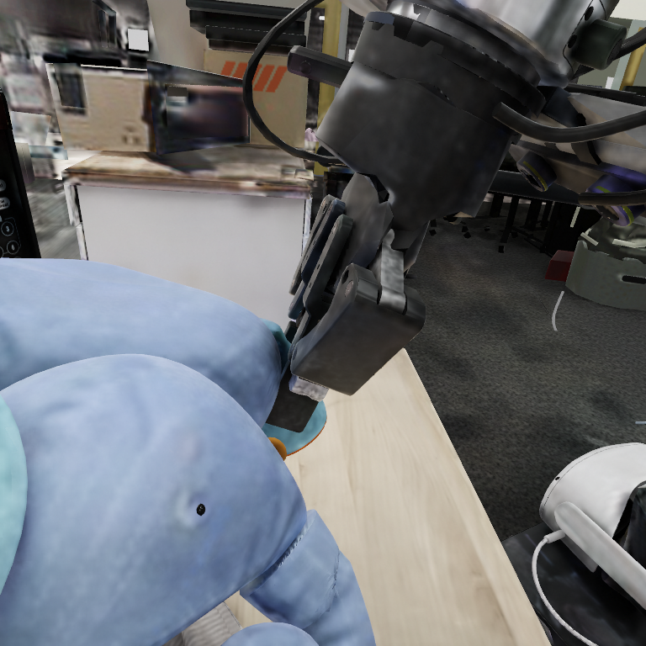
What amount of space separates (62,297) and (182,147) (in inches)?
71.30

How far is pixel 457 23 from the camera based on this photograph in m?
0.154

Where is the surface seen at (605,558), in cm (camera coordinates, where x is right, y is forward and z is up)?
(25.5, 43.0, -21.2)

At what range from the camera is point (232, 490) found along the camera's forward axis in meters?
0.129

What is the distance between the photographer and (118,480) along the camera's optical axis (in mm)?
107

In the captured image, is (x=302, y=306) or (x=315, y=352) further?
(x=302, y=306)

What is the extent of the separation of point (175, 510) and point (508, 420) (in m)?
1.975

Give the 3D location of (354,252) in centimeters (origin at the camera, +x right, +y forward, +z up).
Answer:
(1.2, 18.4, 2.7)

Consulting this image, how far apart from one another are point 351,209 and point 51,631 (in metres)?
0.174

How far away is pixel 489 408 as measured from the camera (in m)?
1.963

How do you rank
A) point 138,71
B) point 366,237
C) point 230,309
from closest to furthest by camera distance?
point 366,237 → point 230,309 → point 138,71

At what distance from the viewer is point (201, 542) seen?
4.61 inches

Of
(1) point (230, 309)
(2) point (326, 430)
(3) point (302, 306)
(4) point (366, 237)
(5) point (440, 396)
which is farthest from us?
(5) point (440, 396)

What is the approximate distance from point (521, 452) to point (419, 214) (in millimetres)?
1783

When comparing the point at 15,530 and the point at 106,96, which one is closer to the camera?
the point at 15,530

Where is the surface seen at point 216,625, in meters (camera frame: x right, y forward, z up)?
(-0.061, 0.273, -0.173)

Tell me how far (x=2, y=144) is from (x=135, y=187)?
50.51 inches

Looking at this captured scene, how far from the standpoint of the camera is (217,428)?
13.2cm

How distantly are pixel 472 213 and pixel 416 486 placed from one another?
11.29 inches

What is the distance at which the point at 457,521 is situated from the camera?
0.379m

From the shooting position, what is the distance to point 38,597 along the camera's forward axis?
9.3 cm

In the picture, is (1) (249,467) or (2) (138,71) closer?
(1) (249,467)

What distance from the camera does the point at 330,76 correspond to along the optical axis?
2.048 feet
